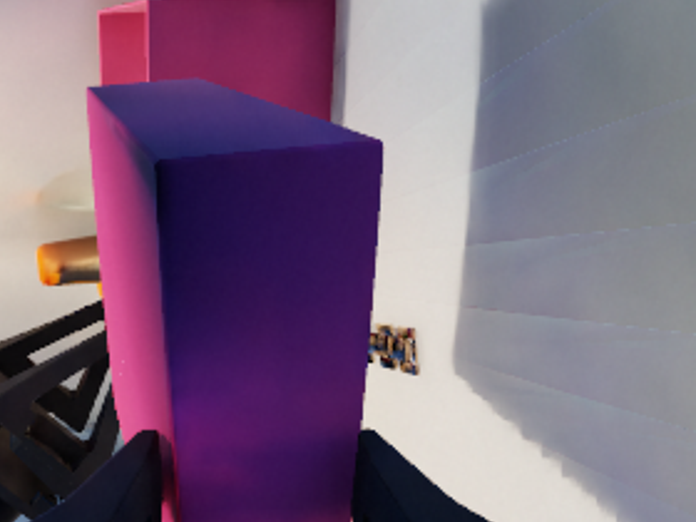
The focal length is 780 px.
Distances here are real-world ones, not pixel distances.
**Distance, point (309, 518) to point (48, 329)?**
roughly 30.8cm

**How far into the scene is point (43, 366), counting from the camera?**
roughly 32.8cm

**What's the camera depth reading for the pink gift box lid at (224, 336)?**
roughly 10.4cm

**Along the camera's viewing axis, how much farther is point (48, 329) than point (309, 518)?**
roughly 26.7cm

